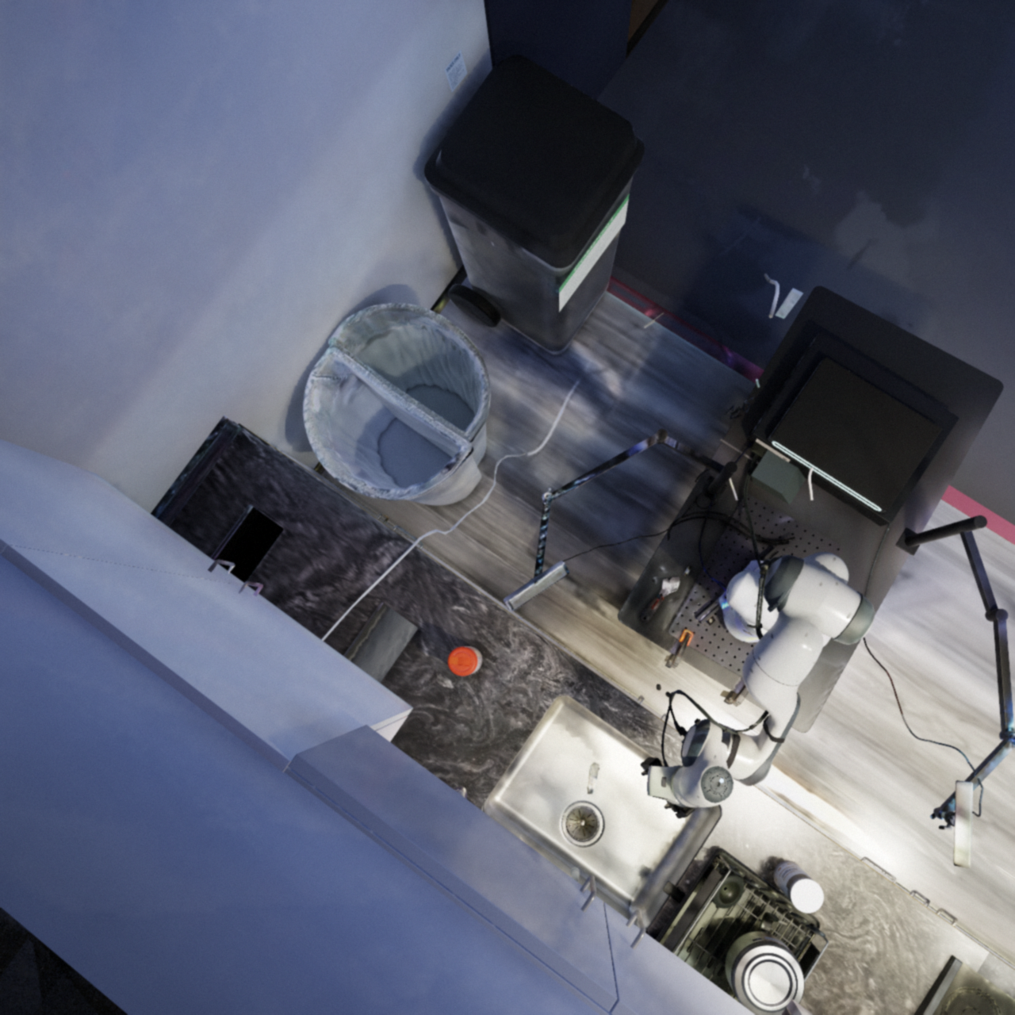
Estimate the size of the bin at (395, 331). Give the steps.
True span ≈ 51.5 cm
Edge pixels: (361, 310), (488, 413)
Span in pixels = √((488 − 361)² + (413 − 310)²) = 164 px
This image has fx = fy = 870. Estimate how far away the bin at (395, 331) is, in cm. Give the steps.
Distance from the camera = focal length × true span / span in pixels = 870 × 51.5 / 164 = 273.2 cm
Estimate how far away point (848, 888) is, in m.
2.220
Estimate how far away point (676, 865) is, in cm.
234.5
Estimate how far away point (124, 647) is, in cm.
108.8
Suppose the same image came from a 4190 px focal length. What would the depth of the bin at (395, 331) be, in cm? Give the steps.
Distance from the camera = focal length × true span / span in pixels = 4190 × 51.5 / 164 = 1315.8 cm
